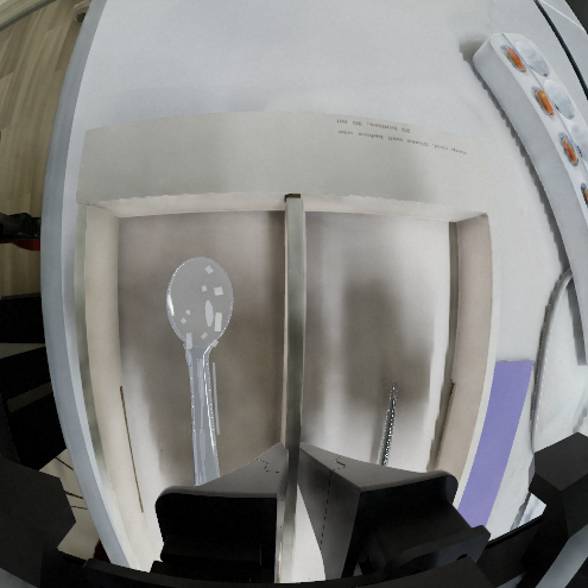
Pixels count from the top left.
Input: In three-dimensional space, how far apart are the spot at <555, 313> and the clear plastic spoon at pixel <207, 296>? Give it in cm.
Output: About 25.9 cm
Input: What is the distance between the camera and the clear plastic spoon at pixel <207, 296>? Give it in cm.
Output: About 12.7 cm
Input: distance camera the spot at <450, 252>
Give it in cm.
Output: About 14.1 cm
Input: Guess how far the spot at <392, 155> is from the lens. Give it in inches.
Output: About 4.3 in
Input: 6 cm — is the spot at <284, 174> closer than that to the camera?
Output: No
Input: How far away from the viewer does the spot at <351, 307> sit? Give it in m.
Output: About 0.136 m
